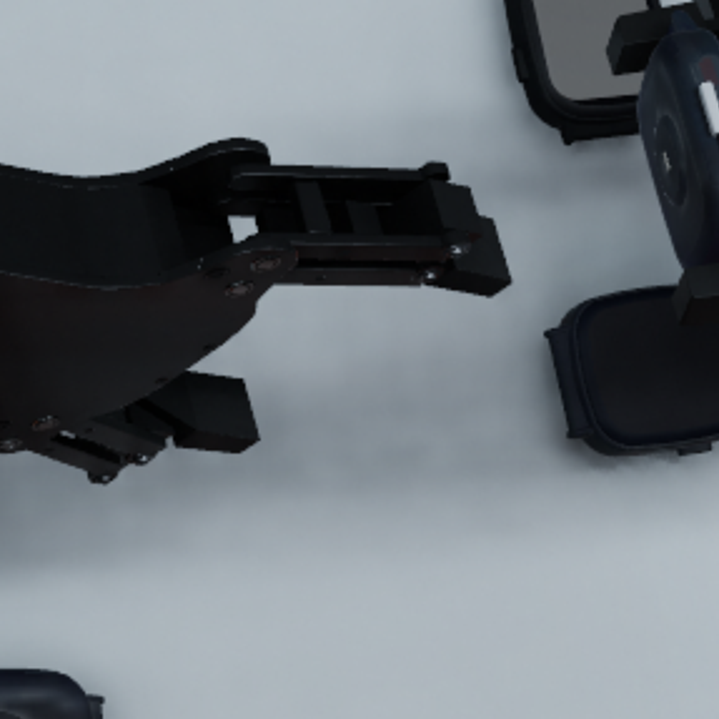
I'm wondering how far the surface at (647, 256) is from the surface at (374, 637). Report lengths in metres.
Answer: 0.131 m
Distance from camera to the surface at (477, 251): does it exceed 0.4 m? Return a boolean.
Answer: true
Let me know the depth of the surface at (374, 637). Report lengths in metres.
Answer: 0.991 m
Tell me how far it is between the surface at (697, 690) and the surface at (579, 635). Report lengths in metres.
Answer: 0.035 m
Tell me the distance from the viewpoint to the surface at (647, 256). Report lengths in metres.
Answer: 1.047 m
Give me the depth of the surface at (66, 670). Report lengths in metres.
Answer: 0.956 m
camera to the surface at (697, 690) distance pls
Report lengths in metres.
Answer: 1.024 m
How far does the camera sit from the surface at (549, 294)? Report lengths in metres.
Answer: 1.033 m
